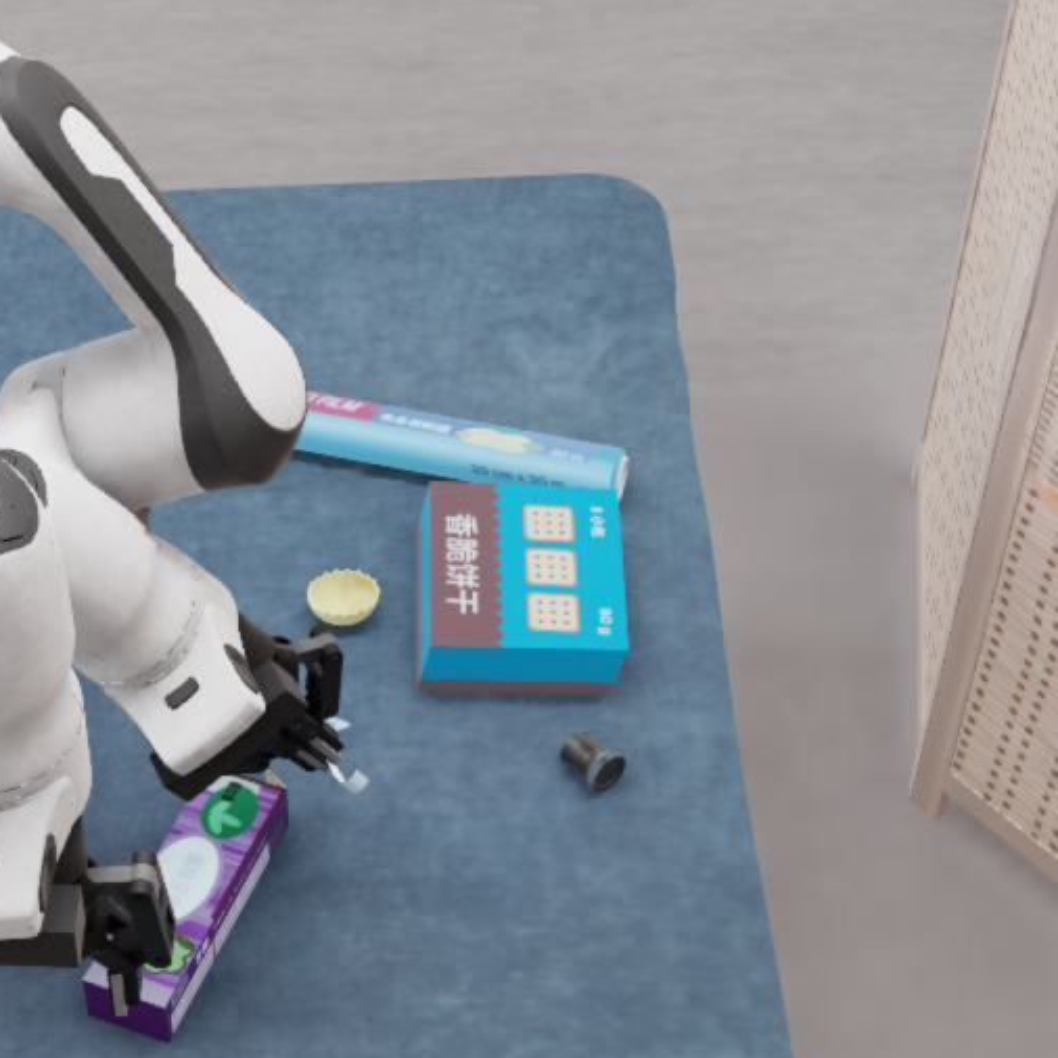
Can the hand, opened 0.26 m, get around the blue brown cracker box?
Yes.
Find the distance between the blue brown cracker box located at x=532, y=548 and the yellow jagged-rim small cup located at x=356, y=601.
0.13 m.
